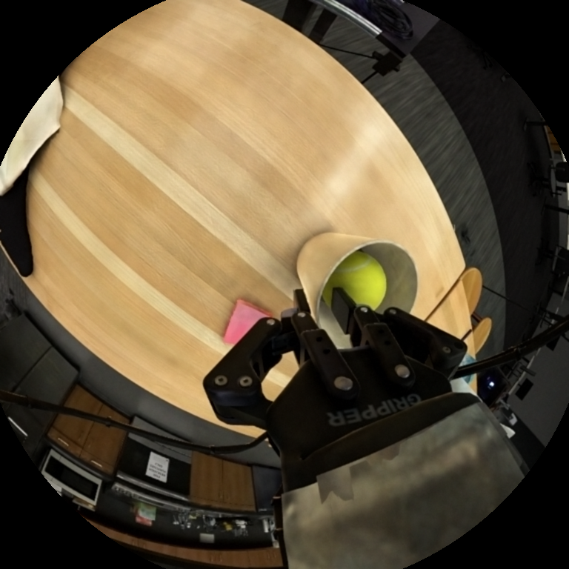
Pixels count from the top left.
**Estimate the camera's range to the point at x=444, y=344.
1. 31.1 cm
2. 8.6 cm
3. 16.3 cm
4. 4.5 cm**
2

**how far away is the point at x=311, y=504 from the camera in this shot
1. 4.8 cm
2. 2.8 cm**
2

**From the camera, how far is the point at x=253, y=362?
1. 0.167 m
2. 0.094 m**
2

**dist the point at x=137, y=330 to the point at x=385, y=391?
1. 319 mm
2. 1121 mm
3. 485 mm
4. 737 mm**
1

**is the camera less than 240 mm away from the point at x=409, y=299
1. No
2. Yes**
2

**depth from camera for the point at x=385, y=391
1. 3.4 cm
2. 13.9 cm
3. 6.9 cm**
3

